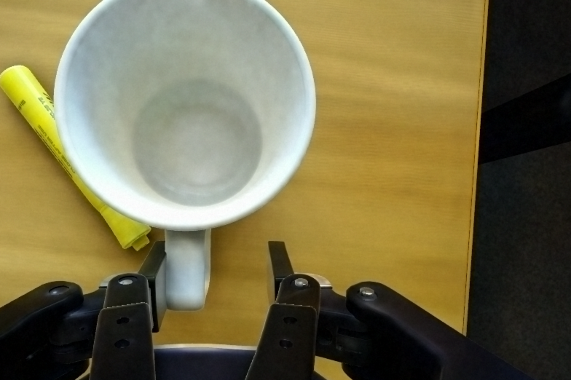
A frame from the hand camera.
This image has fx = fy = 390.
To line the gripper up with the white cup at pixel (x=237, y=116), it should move 0.8 cm right and 5.8 cm up.
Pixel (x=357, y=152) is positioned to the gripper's right.
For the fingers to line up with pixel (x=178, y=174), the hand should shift 2.6 cm left.
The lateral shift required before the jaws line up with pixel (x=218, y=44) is 0.1 cm left.
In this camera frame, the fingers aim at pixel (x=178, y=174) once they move up.
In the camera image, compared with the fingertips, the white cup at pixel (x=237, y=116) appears higher.
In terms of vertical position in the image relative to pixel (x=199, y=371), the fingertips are further up.
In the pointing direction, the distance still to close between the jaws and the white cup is 7.4 cm.
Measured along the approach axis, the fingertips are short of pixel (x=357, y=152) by 7.9 cm.
